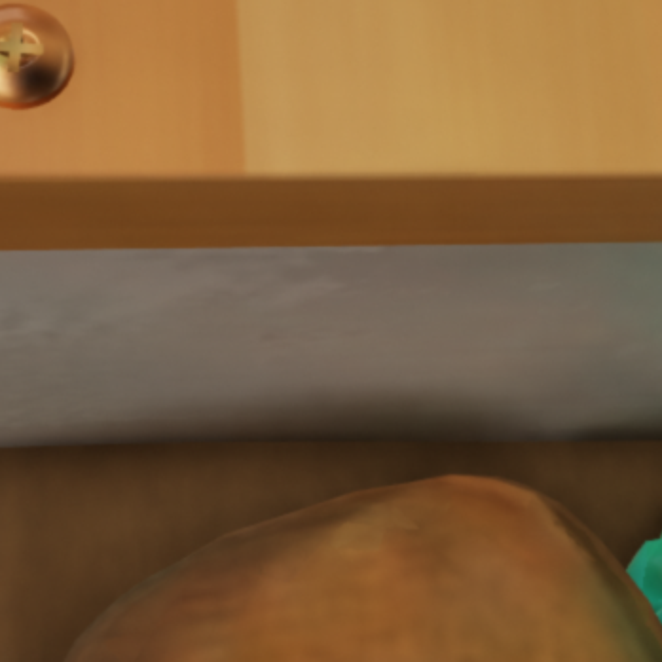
Input: Is point [552, 386] nearer the camera than point [346, 657] is? True or false?
Output: false
Input: I need to know which of point [391, 260] and point [8, 611] is farther from the camera. Reply in plain English.
Output: Looks like point [8, 611].
Input: Estimate the distance from the camera to point [642, 461]. Reply in plain English.
Output: 17.3cm.
Input: Compared with point [397, 6], is point [55, 613] closer to the camera? True or false?
Output: false
